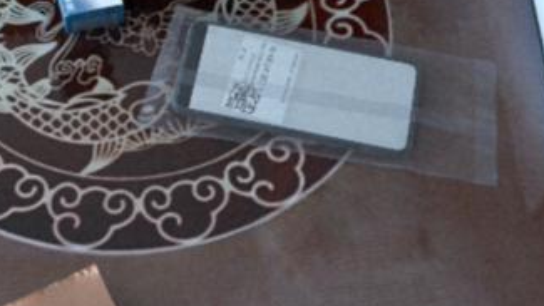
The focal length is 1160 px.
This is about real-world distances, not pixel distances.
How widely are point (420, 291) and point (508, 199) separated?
94mm

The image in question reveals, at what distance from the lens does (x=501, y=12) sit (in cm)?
87.0

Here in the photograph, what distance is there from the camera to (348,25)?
0.85 meters

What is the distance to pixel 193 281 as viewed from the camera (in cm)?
76.3

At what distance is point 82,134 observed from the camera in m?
0.80

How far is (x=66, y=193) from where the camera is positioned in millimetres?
780

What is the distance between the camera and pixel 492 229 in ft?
2.61

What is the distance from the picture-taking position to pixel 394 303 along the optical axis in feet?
2.52

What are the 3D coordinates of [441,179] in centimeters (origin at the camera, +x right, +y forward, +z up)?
(11.7, 80.9, -1.8)

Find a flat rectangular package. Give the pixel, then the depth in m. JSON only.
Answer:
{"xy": [442, 132], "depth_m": 0.815}

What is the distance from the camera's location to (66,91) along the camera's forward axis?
0.81 metres

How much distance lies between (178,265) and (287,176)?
9.8 cm

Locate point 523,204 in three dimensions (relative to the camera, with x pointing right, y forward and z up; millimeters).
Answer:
(173, 806, -36)

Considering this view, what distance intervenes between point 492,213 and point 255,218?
16.4 cm
